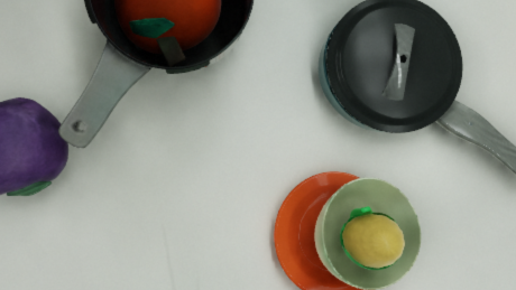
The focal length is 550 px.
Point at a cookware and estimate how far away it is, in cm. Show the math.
Pixel: (396, 67)
Edge pixels: (326, 64), (462, 64)
Size in the image = 462 − 326 = 136 px
True size ≈ 11.3 cm
Distance from the camera = focal length × true size ÷ size in the image = 550 × 11.3 ÷ 136 = 45.7 cm
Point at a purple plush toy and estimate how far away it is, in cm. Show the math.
Pixel: (10, 162)
Edge pixels: (1, 102), (1, 194)
Size in the image = 194 − 102 = 92 px
True size ≈ 6.5 cm
Distance from the camera = focal length × true size ÷ size in the image = 550 × 6.5 ÷ 92 = 38.9 cm
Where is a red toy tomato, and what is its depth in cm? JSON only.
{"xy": [167, 16], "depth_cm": 38.5}
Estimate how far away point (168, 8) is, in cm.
38.3
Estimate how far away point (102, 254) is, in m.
0.434
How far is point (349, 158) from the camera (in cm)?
46.4
